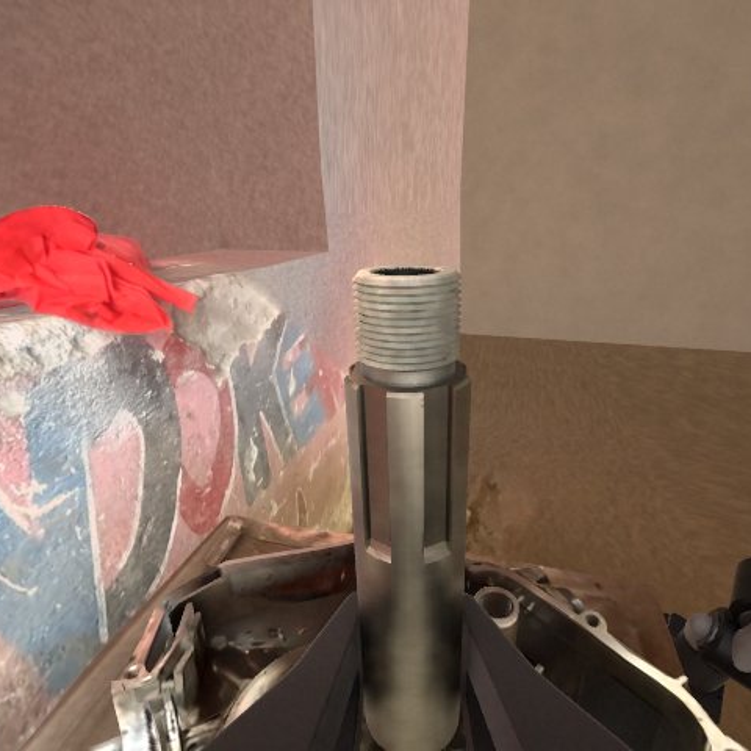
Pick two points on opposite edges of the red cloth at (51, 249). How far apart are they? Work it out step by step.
Real span ≈ 9.6 cm
Opposite edges: (43, 312), (57, 206)
Span in the image = sqrt((57 - 43)^2 + (312 - 206)^2) = 107 px
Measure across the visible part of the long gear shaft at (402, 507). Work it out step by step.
Real span ≈ 1.9 cm
Opposite edges: (352, 507), (465, 507)
Span in the image = 465 - 352 = 113 px
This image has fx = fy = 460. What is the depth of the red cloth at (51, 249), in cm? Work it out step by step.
Depth = focal length * real span / span in the image = 460 * 9.6 / 107 = 41.3 cm
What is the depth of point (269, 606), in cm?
30.5
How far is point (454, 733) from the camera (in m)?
0.097
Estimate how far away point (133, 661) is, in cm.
22.7
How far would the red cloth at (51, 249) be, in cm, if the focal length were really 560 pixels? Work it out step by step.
Depth = focal length * real span / span in the image = 560 * 9.6 / 107 = 50.2 cm
